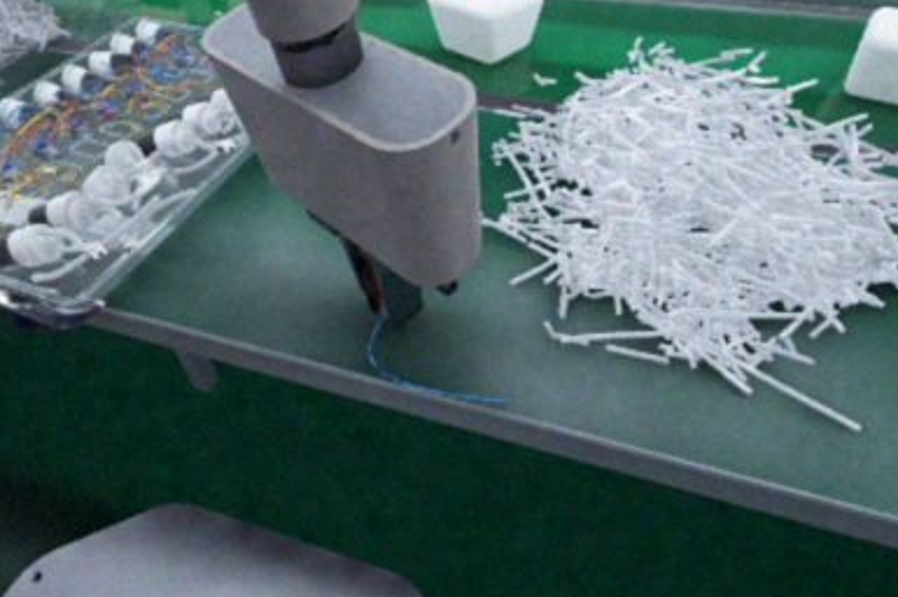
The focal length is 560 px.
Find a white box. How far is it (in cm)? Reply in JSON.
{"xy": [481, 12], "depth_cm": 58.9}
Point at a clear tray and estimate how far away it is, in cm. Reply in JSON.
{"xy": [141, 215], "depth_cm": 39.0}
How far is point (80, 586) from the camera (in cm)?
66.1
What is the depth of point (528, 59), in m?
0.65
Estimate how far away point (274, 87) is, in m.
0.24
